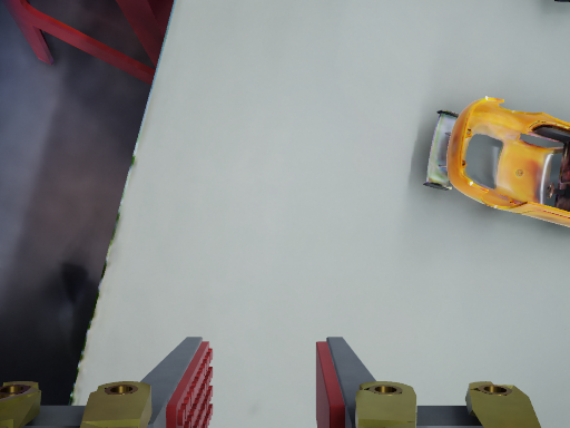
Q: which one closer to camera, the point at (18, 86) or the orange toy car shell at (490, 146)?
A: The nearer one is the orange toy car shell at (490, 146).
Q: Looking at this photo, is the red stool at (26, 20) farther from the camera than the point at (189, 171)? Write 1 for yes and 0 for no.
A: 1
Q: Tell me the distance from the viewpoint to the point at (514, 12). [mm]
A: I'd say 394 mm.
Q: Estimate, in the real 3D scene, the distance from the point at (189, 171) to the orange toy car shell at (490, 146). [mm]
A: Roughly 171 mm.
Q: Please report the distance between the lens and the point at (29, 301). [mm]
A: Somewhere near 1061 mm.
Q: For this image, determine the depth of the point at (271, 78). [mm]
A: Around 389 mm.
